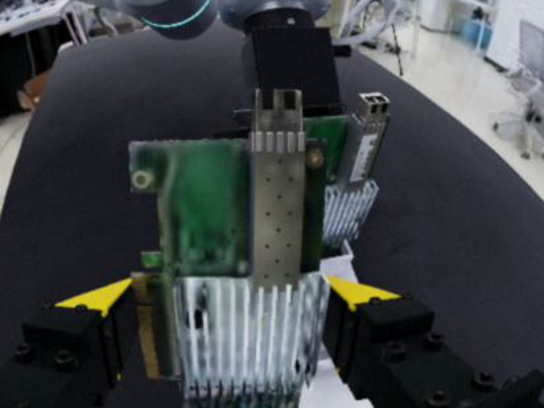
Checking: how far is the network port card at 217,272 from my camera right now?
Answer:
10.2 cm.
Guess how far the silver optical module at 376,111 is from the lens.
Answer:
13.9 cm.
The spot at 101,367 closer than 10 cm to the lens?
Answer:
Yes.
When you look at this picture and think about how far things are from the camera, which would you say is nearer, the spot at 28,329 or the spot at 54,275?
Answer:
The spot at 28,329.
